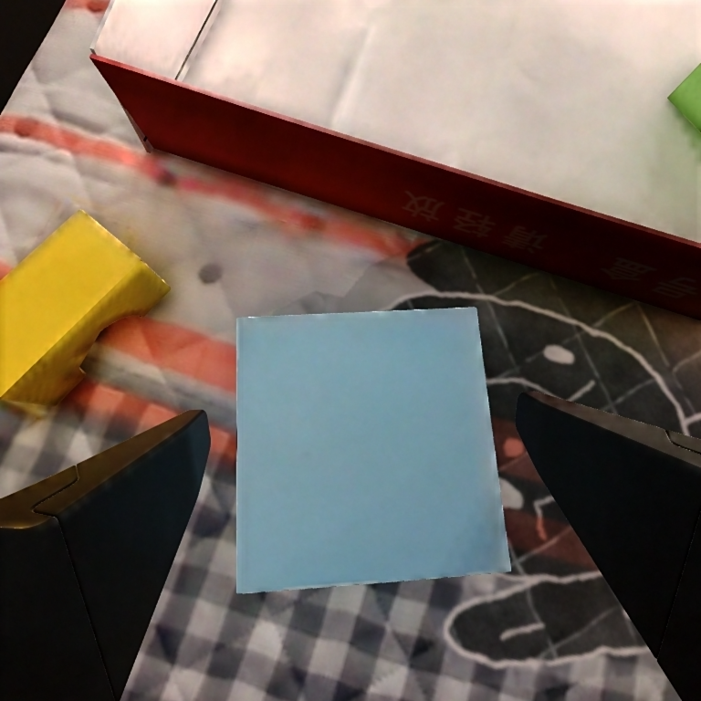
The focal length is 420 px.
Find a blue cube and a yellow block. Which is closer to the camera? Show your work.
Blue cube: at (330, 413), depth ≈ 9.6 cm
Yellow block: at (34, 336), depth ≈ 12.9 cm
Compare the depths: 9.6 < 12.9
Closer to the camera: blue cube
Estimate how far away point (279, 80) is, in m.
0.18
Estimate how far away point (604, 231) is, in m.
0.13
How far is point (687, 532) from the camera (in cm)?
6.4
